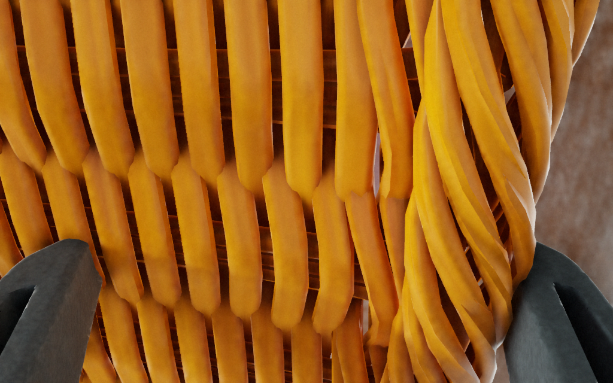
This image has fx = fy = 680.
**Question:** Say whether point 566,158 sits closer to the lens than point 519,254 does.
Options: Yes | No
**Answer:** No

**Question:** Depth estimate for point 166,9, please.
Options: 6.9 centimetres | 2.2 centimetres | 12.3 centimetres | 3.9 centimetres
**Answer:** 6.9 centimetres

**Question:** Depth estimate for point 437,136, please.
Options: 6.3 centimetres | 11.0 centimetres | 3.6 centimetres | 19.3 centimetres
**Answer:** 6.3 centimetres

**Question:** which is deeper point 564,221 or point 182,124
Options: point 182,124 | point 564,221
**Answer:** point 564,221

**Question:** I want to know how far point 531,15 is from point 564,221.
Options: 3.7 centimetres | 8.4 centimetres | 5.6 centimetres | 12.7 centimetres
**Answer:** 5.6 centimetres

